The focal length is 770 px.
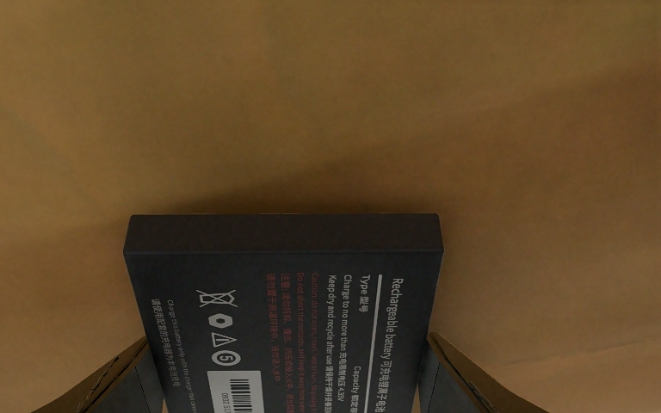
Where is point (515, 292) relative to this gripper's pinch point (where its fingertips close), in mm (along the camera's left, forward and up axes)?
(-44, 8, 6)

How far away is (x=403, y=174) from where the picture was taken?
12.9cm

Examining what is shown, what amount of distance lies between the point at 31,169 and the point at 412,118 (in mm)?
64

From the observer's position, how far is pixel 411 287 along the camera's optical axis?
0.125m

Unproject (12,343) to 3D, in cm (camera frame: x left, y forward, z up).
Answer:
(6.9, 16.8, -3.0)

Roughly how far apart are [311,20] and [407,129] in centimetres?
2.5

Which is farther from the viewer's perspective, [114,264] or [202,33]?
[114,264]

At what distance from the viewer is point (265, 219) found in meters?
0.121

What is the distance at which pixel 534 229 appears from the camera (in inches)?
5.43

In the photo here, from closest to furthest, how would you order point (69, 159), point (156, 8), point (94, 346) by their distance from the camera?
1. point (156, 8)
2. point (69, 159)
3. point (94, 346)

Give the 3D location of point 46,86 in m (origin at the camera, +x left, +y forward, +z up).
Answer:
(0.043, 0.117, 0.018)

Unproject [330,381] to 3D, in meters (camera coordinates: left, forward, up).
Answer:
(0.000, 0.146, -0.033)

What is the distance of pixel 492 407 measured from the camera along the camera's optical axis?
101 mm

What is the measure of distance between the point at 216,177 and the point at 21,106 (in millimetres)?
32

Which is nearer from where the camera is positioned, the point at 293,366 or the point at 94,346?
the point at 293,366

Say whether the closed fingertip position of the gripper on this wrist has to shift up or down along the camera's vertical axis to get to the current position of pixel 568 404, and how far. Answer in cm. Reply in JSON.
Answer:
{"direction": "down", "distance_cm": 2.4}

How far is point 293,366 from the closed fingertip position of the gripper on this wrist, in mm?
7

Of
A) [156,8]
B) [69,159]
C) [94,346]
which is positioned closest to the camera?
[156,8]

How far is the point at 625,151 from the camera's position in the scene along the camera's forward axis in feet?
0.407

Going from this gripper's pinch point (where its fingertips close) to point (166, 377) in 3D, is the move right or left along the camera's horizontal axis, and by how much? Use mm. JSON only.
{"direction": "left", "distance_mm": 23}

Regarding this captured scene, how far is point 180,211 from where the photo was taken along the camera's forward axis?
0.448 ft

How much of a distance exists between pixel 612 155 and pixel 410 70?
38mm

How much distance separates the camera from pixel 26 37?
0.111 m

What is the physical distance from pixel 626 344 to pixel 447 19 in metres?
0.091

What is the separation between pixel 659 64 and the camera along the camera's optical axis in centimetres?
11.2
